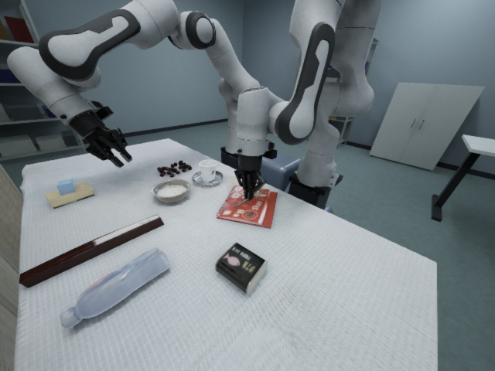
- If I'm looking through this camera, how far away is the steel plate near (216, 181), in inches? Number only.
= 31.9
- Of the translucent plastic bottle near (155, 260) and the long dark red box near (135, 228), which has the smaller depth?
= translucent plastic bottle
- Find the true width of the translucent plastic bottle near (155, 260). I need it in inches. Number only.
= 2.2
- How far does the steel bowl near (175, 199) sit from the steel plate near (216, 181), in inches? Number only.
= 8.3
